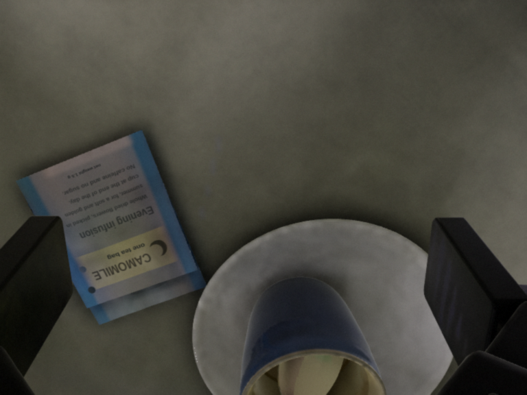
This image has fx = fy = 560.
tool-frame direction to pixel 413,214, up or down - down
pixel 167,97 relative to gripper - 41 millimetres left / 8 millimetres up / 130 millimetres forward
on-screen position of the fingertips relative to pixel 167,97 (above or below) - below
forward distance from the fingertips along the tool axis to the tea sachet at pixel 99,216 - 123 millimetres
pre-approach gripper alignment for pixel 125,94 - 61 millimetres left / 10 millimetres up
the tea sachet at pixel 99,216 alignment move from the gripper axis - 78 millimetres left / 50 millimetres down
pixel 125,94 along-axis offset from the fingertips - 130 millimetres
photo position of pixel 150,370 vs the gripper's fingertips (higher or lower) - lower
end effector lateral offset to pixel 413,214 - 81 millimetres right
